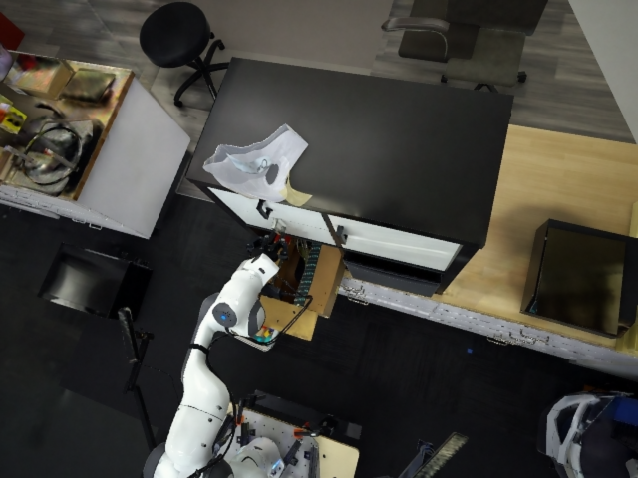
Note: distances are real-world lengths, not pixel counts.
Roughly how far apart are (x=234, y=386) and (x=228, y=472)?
1.621m

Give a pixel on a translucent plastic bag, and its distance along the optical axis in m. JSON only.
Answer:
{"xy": [264, 182], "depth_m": 0.980}

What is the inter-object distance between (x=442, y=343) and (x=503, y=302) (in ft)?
2.875

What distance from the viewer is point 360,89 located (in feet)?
3.395

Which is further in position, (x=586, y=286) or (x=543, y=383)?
(x=543, y=383)

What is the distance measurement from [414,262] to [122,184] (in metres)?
1.938

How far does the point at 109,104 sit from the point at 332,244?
1661 mm

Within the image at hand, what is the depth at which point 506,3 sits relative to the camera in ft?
7.193

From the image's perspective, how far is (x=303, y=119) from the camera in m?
1.038

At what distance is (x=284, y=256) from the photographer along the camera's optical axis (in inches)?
45.74

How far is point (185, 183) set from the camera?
296.2 cm

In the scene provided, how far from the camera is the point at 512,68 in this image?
89.08 inches

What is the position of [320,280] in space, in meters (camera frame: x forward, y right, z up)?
(1.410, 0.005, -0.147)

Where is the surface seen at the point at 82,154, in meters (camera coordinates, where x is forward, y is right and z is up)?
(2.104, -1.257, 0.447)

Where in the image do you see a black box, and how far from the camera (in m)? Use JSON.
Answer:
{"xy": [632, 245], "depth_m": 1.383}

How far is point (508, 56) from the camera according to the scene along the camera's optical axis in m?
2.289

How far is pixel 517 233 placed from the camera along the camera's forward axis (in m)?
1.613

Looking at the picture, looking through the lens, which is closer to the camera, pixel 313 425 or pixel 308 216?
pixel 308 216

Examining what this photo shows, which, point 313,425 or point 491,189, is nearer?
point 491,189
